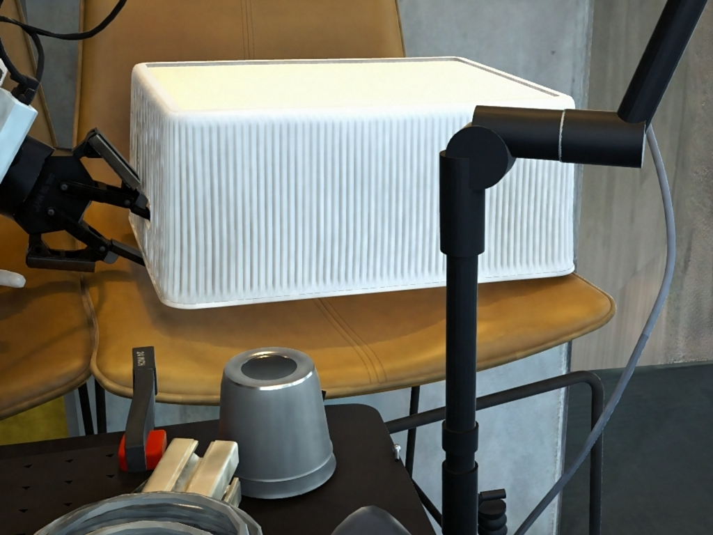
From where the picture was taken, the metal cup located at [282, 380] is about 65 centimetres away.
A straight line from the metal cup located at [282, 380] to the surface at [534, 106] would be 40 centimetres long.
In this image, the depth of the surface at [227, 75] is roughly 102 centimetres.
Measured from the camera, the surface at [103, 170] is 117 centimetres away.
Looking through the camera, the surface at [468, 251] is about 56 centimetres away.
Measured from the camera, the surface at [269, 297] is 90 centimetres away.
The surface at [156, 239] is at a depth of 91 centimetres.
